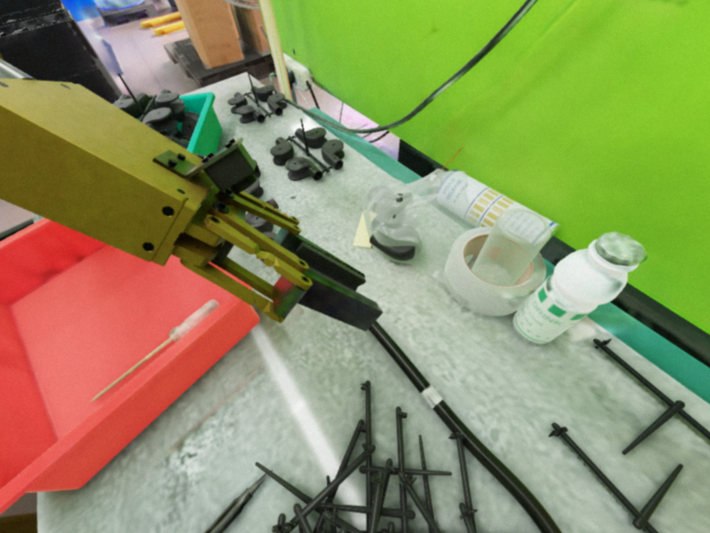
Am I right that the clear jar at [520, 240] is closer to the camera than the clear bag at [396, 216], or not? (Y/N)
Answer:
Y
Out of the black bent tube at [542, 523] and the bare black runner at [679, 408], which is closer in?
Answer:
the black bent tube
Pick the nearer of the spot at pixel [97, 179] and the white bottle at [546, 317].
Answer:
the spot at pixel [97, 179]
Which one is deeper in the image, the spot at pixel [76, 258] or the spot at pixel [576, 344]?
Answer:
the spot at pixel [76, 258]
